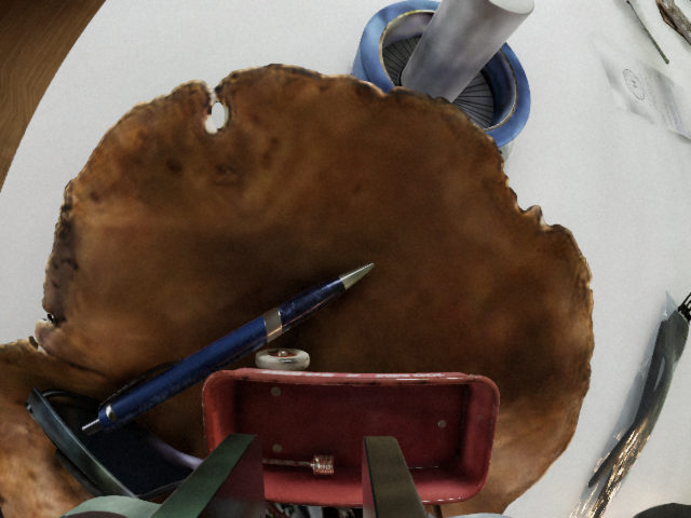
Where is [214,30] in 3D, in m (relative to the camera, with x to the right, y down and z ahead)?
(-0.077, -0.134, 0.168)

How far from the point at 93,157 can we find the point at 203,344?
87 millimetres

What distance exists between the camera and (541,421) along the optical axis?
0.133m

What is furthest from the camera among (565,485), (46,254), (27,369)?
(565,485)

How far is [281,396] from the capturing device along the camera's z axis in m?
0.124

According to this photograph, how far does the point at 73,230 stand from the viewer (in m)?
0.100

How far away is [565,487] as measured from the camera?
175mm

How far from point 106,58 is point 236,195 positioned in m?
0.149

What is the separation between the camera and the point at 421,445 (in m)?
0.122

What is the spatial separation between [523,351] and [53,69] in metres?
1.483

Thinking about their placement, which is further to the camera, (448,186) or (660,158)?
(660,158)

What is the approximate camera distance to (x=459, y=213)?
0.136 m

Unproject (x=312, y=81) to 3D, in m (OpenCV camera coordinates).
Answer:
(-0.012, -0.062, 0.113)

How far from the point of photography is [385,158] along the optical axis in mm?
130

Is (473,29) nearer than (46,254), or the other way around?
(473,29)

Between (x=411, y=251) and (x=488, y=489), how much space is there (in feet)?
0.377

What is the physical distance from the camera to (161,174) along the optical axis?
114 millimetres

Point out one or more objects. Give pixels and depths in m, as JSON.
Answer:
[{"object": "blue pen", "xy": [152, 395], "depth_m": 0.113}]
